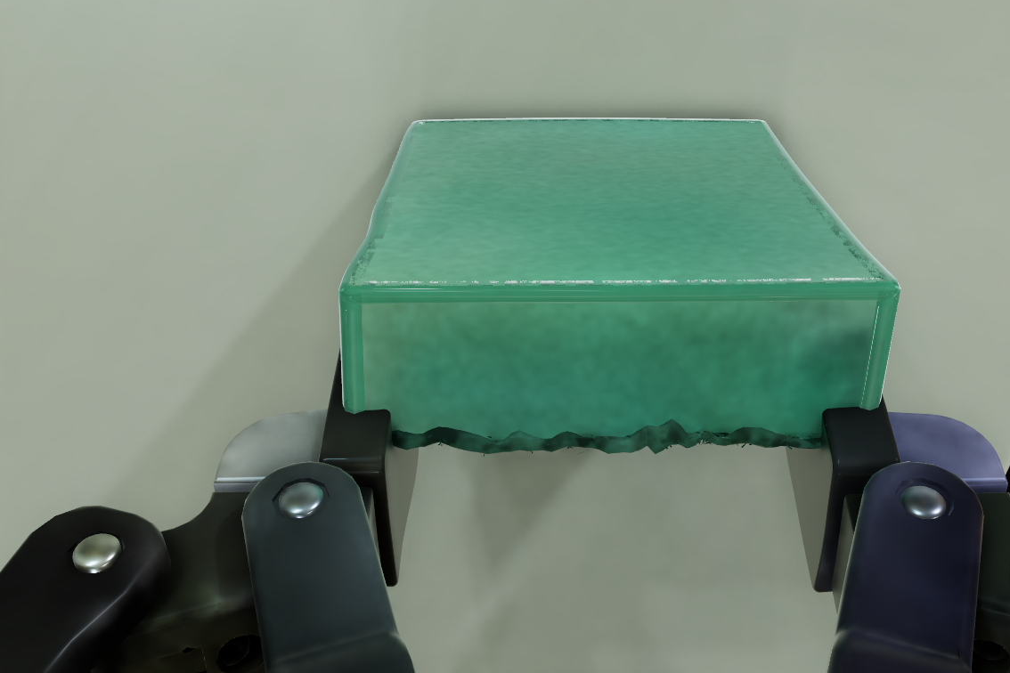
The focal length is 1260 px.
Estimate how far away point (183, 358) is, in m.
0.212
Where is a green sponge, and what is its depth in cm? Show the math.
Pixel: (521, 255)
Endpoints: (338, 289), (897, 281)
Size in pixels = sqrt((897 - 338)^2 + (289 - 281)^2) = 559 px
Physical size: about 6.0 cm
Depth = focal length * physical size / size in pixels = 1260 * 6.0 / 559 = 13.5 cm
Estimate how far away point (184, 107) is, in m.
0.213
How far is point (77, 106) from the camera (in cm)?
21.3
